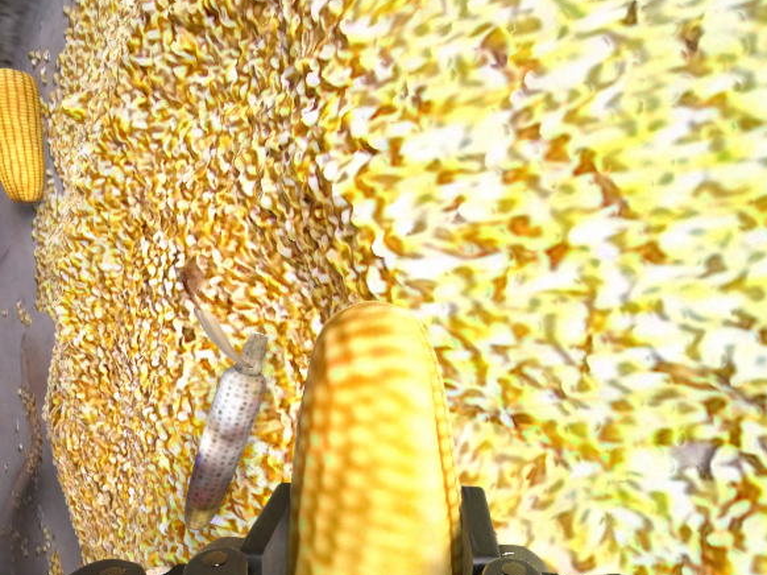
What is the remaining forward travel for the fingers to reach the pale bare cob at (220, 454), in centimeters? Tell me briefly. Answer: Around 20.5 cm forward.
How far across, left or right, is the pale bare cob at (220, 454) from the jaws, in centimeters? Tell me briefly. Answer: Looks like 13.0 cm left.
